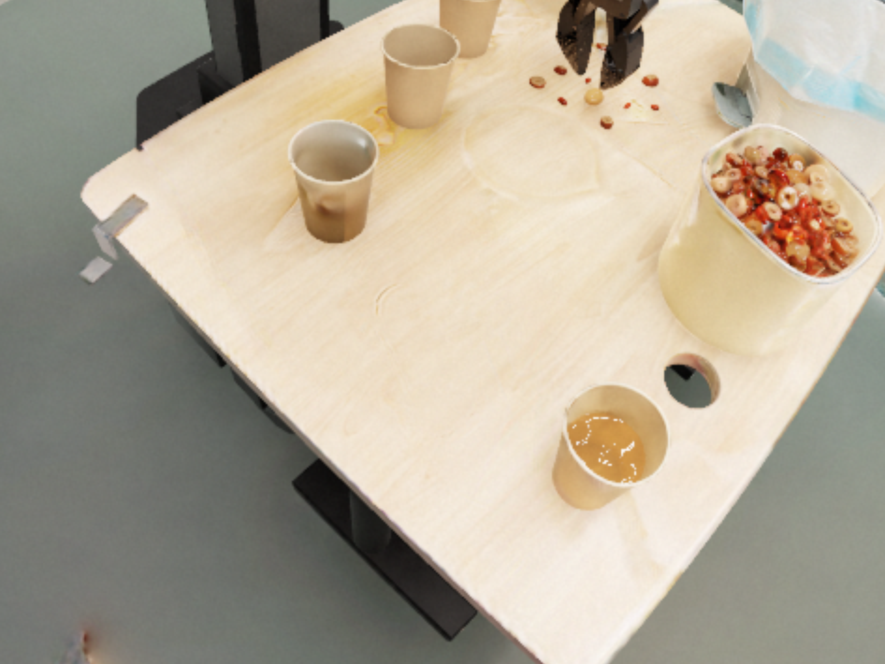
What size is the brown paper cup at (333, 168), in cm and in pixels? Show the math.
True size: about 10.1 cm
Edge pixels: (333, 119), (333, 242)
Apparent size = 242 - 119 = 123 px
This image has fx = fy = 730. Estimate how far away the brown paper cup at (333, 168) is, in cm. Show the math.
Distance from the camera = focal length * true size / apparent size = 730 * 10.1 / 123 = 59.9 cm
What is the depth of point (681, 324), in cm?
58.5
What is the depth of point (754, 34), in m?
0.615
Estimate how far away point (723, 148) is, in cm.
51.4
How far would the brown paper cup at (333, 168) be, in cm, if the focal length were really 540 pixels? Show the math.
Distance from the camera = focal length * true size / apparent size = 540 * 10.1 / 123 = 44.3 cm
